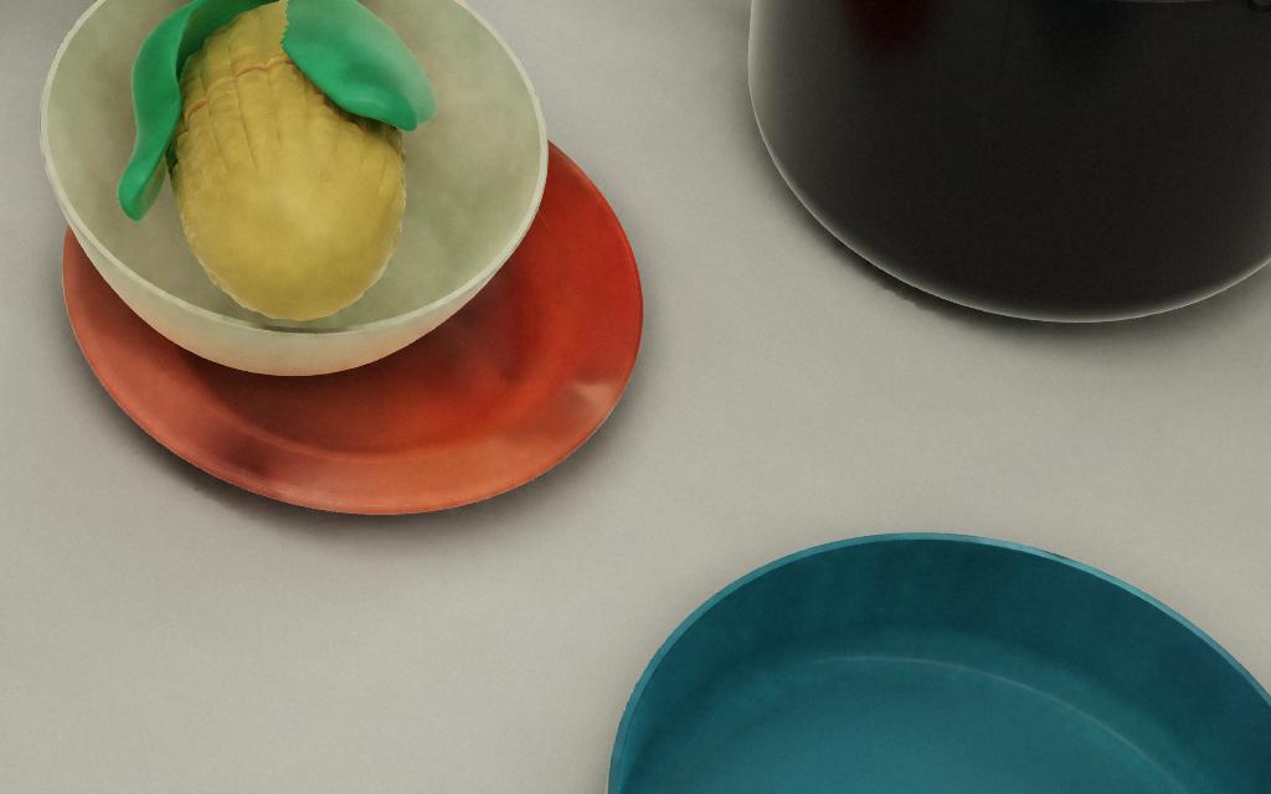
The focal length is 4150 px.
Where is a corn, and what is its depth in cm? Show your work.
Pixel: (307, 211)
Edges: (136, 138), (404, 170)
Size in the image = √((404 − 136)² + (170 − 138)²) = 270 px
Real size ≈ 4.4 cm
Depth = focal length × real size ÷ size in the image = 4150 × 4.4 ÷ 270 = 67.6 cm
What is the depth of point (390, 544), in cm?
67.3
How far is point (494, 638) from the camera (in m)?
0.665
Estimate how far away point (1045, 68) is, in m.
0.667
